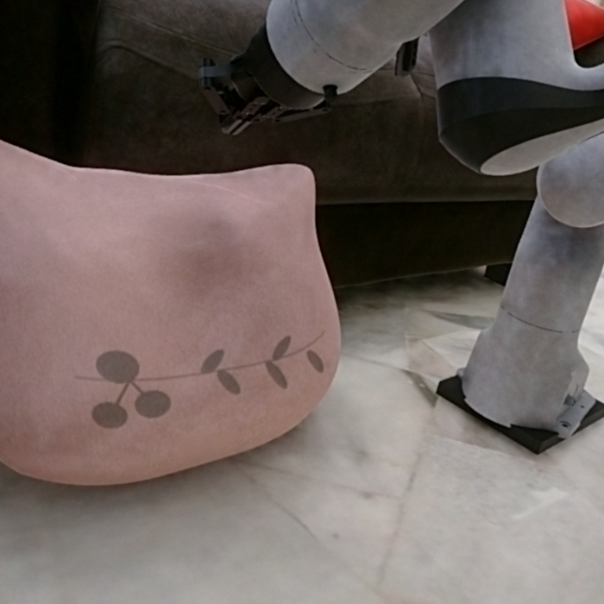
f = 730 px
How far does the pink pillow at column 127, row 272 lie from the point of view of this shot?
approx. 0.654m
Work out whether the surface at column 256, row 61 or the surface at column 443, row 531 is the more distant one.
the surface at column 443, row 531
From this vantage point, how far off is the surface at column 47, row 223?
approx. 0.637m
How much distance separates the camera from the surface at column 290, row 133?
approx. 0.895m
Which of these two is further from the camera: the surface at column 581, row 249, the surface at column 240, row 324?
the surface at column 581, row 249
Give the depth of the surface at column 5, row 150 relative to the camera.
approx. 0.668m
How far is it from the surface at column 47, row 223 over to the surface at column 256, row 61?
approx. 0.226m
